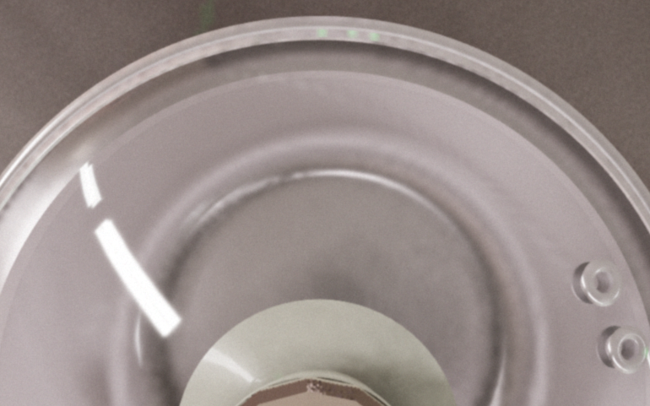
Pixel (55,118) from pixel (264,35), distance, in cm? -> roughly 6.7 cm
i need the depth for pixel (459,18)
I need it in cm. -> roughly 31.3 cm
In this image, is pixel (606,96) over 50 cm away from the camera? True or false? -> false
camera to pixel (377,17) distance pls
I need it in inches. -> roughly 12.4 in
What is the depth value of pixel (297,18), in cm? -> roughly 17.3 cm
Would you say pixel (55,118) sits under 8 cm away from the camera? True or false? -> false
